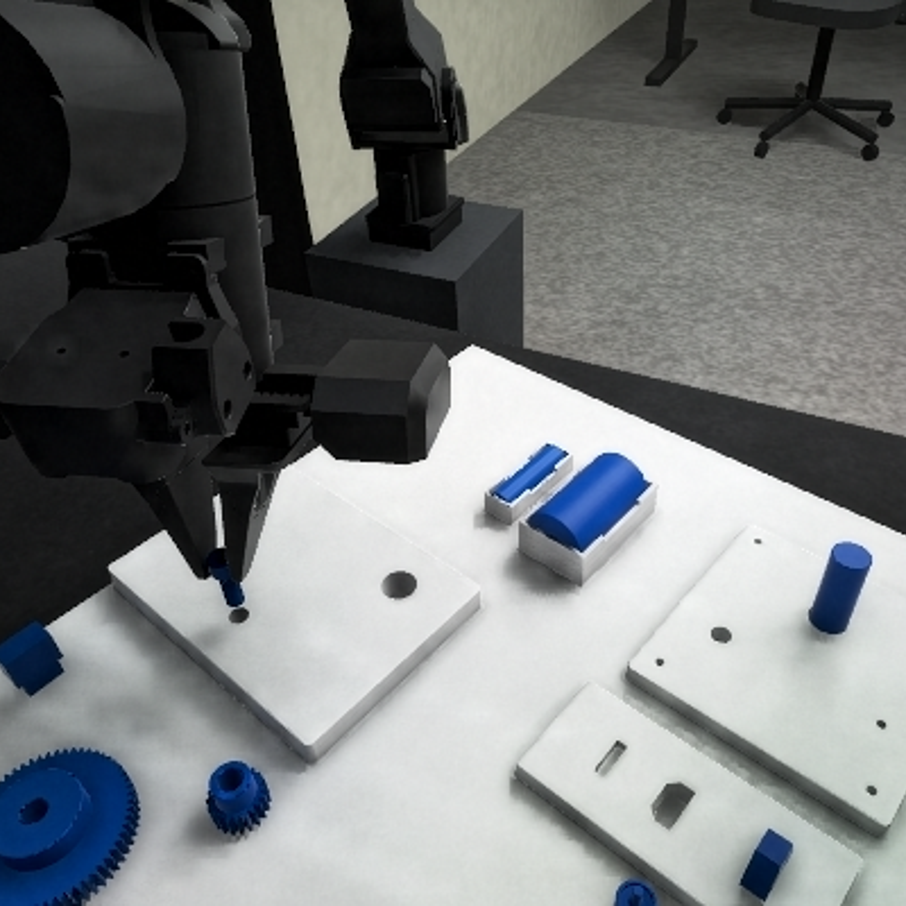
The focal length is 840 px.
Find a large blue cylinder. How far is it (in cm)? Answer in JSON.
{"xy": [576, 510], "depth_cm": 39.6}
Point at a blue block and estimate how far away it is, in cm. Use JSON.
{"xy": [32, 669], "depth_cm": 35.9}
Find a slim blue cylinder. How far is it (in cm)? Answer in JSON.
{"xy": [537, 465], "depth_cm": 44.8}
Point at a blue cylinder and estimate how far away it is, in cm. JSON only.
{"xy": [841, 576], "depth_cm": 34.5}
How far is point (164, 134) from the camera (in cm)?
22.9
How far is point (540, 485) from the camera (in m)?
0.443
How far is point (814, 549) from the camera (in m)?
0.415
